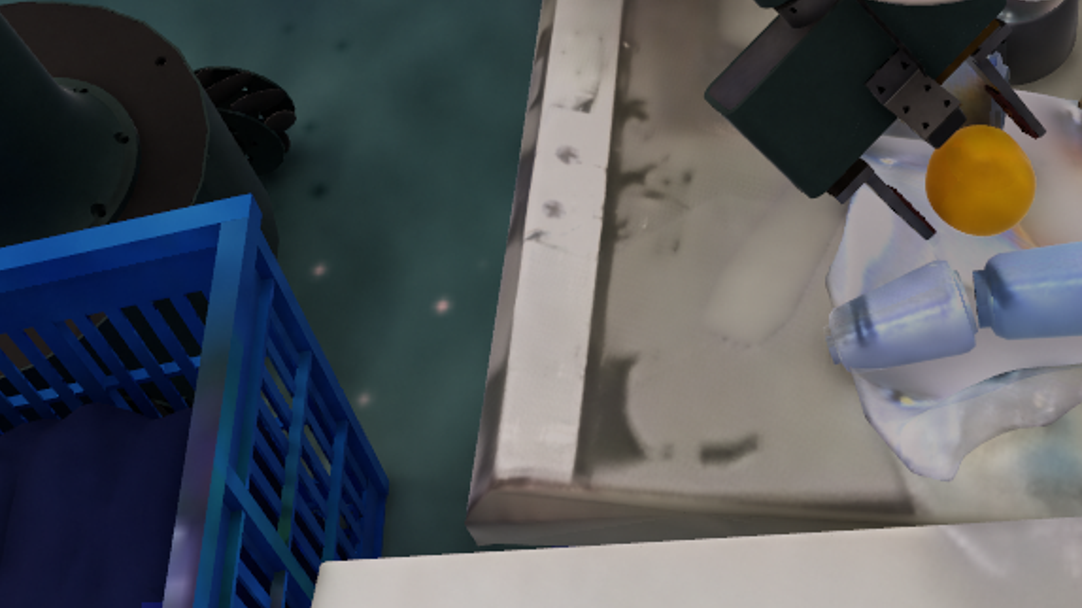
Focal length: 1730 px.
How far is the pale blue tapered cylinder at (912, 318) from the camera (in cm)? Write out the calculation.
Actual size ≈ 7.9 cm
Endpoints: (829, 347), (968, 300)
Apparent size = √((968 - 829)² + (347 - 300)²) = 147 px
Depth = focal length · actual size / apparent size = 1730 · 7.9 / 147 = 93.0 cm
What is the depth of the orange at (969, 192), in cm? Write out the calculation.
Actual size ≈ 6.0 cm
Endpoints: (940, 217), (1021, 148)
Apparent size = √((1021 - 940)² + (217 - 148)²) = 106 px
Depth = focal length · actual size / apparent size = 1730 · 6.0 / 106 = 97.9 cm
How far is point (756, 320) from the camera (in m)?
0.981
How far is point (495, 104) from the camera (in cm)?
203.9
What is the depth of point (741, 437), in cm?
94.1
